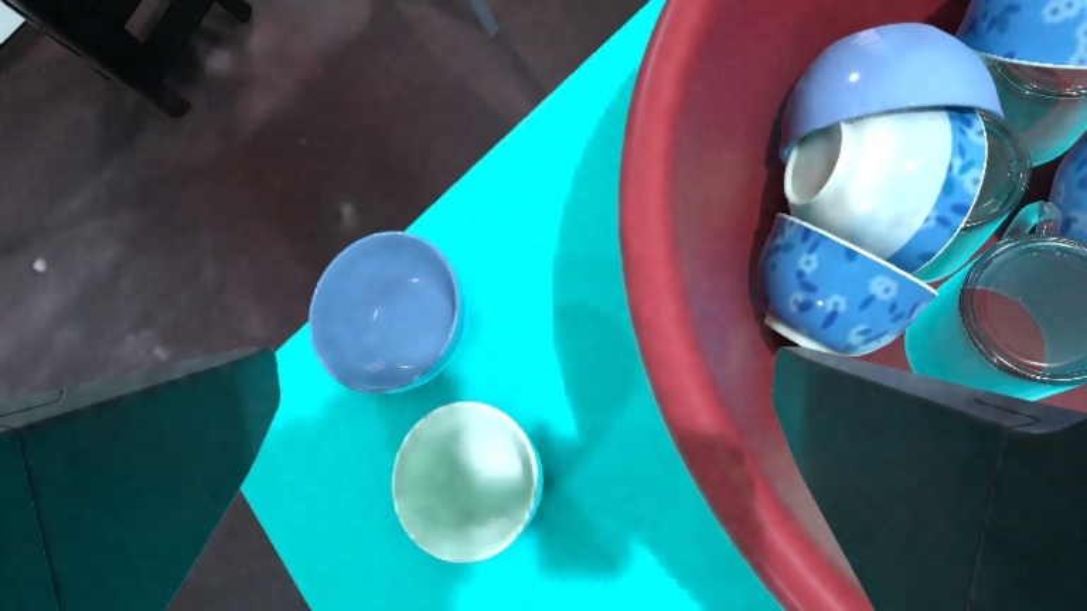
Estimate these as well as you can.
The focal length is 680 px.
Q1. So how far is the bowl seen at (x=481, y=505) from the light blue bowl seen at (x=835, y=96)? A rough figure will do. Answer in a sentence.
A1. Between the bowl seen at (x=481, y=505) and the light blue bowl seen at (x=835, y=96), the distance is 28 centimetres.

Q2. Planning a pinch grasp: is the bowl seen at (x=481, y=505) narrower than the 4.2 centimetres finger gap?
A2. no

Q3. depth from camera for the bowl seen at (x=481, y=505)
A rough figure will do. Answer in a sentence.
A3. In this image, the depth of the bowl seen at (x=481, y=505) is roughly 39 centimetres.

